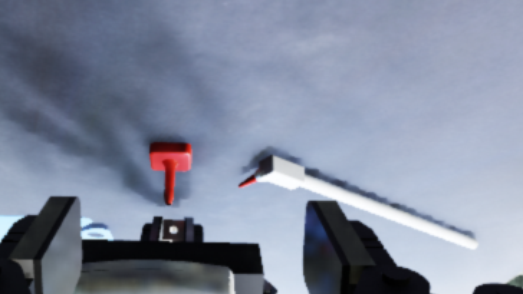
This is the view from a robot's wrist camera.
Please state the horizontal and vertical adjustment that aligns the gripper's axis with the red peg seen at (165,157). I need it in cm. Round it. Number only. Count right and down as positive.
-2, +5
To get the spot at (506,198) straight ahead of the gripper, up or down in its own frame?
down
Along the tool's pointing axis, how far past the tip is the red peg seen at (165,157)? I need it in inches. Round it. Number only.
8
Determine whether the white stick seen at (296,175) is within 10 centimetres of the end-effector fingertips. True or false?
False.
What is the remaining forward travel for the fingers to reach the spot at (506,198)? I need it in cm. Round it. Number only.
26
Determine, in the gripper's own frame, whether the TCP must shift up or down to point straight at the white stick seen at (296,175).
down
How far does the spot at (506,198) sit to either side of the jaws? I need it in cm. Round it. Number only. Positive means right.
+22
